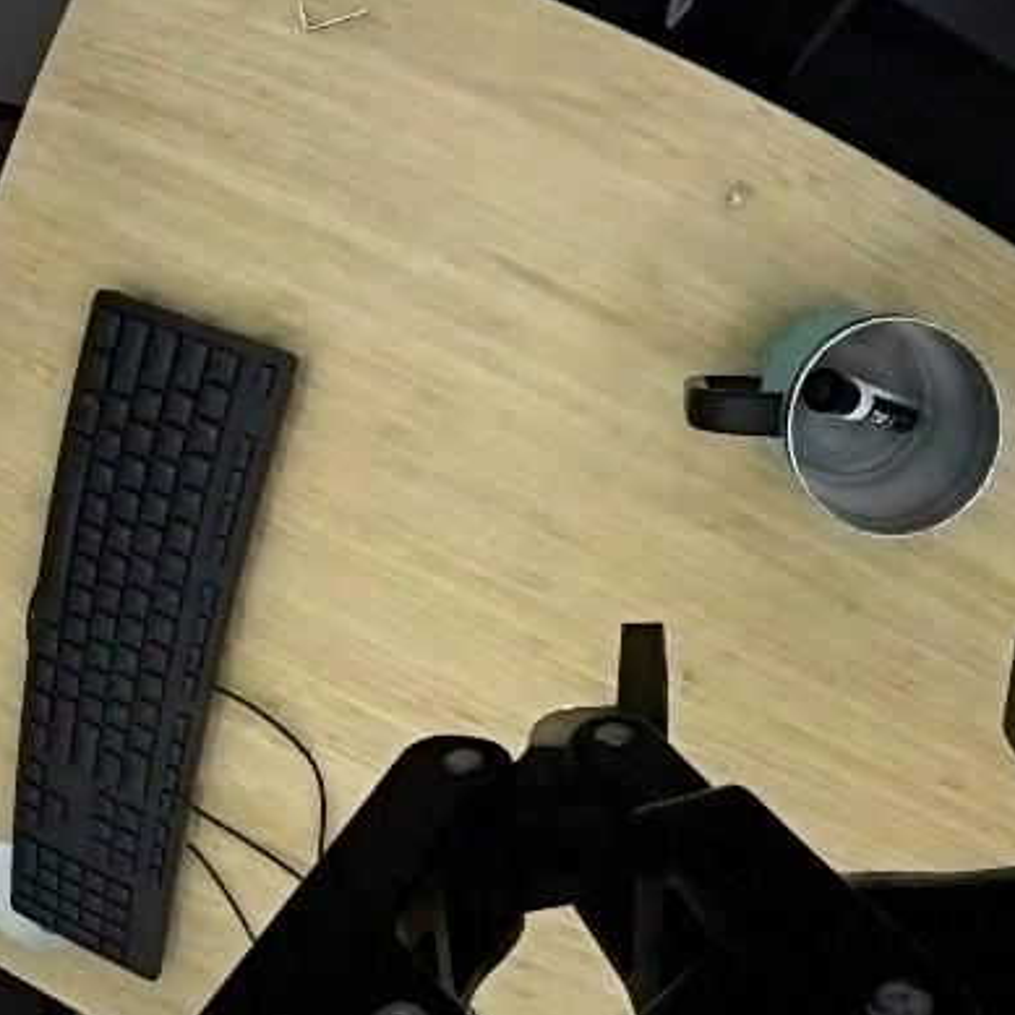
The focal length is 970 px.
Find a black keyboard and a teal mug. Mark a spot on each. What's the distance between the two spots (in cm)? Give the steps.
Black keyboard: pixel (116, 546), depth ~ 48.7 cm
Teal mug: pixel (828, 455), depth ~ 47.4 cm
Gap in the image plane ~ 38.3 cm
Depth gap = 48.7 - 47.4 = 1.3 cm
Straight-line distance = sqrt(gap in the image plane**2 + depth gap**2) = sqrt(38.3**2 + 1.3**2) = 38.3 cm
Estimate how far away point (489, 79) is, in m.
0.429
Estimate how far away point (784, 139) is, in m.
0.436
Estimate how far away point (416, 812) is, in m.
0.103
